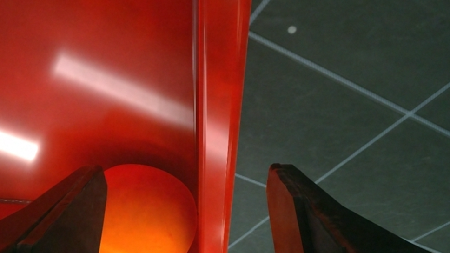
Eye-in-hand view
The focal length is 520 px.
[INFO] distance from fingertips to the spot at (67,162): 0.210m
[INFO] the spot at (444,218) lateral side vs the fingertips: Right
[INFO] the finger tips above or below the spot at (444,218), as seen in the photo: Above
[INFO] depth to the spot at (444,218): 0.370m
